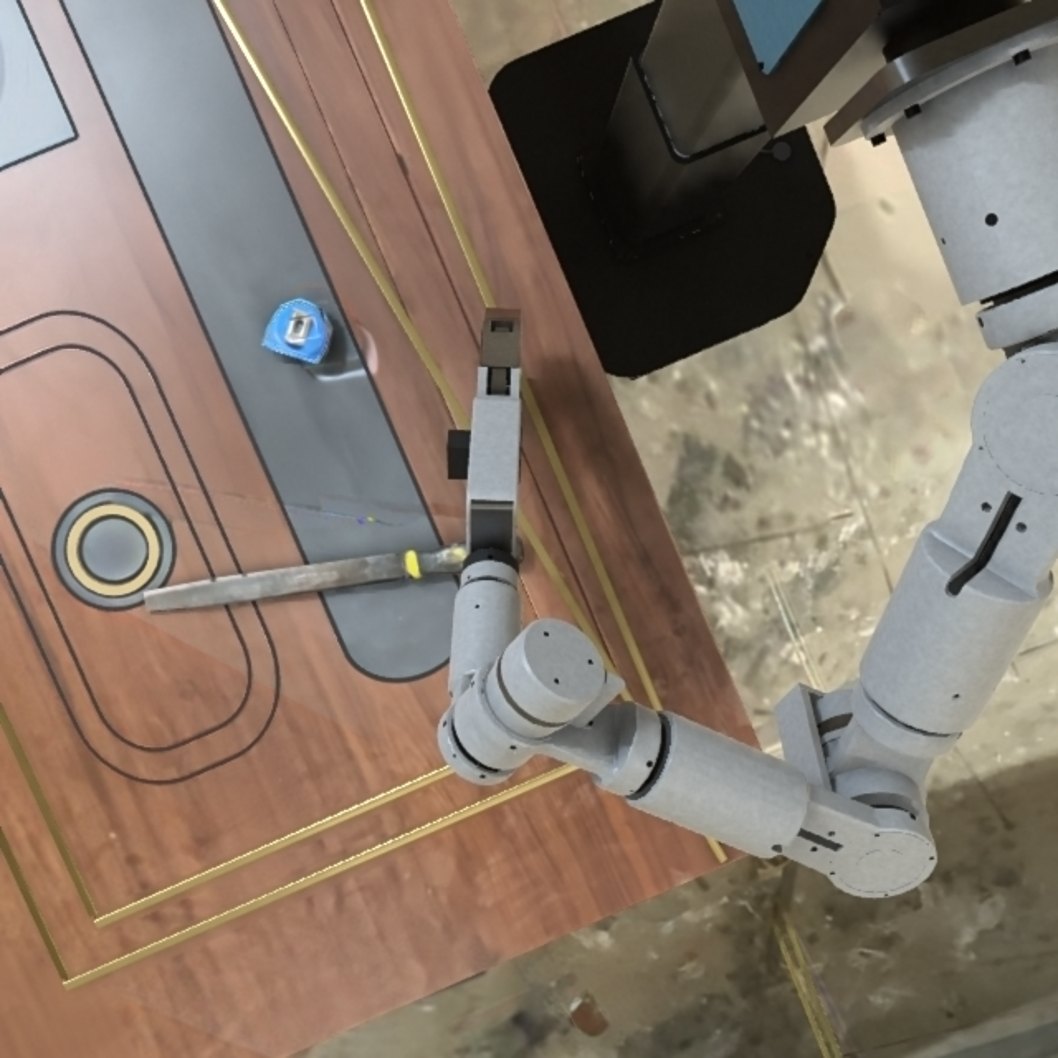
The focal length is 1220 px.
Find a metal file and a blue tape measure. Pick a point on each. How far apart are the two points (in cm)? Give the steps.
Metal file: at (359, 567), depth ≈ 123.4 cm
Blue tape measure: at (300, 324), depth ≈ 119.8 cm
Offset in the image plane ≈ 24.6 cm
Depth offset = 123.4 − 119.8 = 3.6 cm
Distance = √(offset in the image plane² + depth offset²) = √(24.6² + 3.6²) = 24.9 cm
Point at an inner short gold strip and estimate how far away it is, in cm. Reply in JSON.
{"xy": [387, 799], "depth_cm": 125.8}
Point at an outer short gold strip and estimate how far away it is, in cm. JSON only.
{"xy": [182, 936], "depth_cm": 125.9}
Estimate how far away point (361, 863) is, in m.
1.26
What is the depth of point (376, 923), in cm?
126.6
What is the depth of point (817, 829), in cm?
90.7
